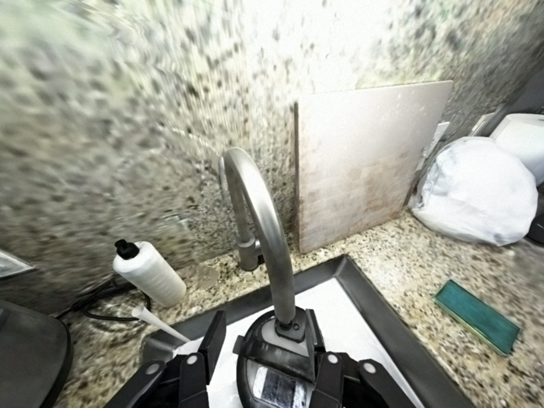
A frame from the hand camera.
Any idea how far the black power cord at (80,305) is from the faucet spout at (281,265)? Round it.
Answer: 0.52 metres
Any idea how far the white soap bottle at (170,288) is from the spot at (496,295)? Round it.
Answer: 0.73 metres
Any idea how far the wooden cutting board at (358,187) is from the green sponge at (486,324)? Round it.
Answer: 0.36 metres
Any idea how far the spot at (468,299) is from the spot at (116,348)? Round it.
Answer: 0.74 metres
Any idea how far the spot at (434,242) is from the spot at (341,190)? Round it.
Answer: 0.35 metres
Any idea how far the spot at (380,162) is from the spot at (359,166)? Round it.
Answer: 0.07 metres
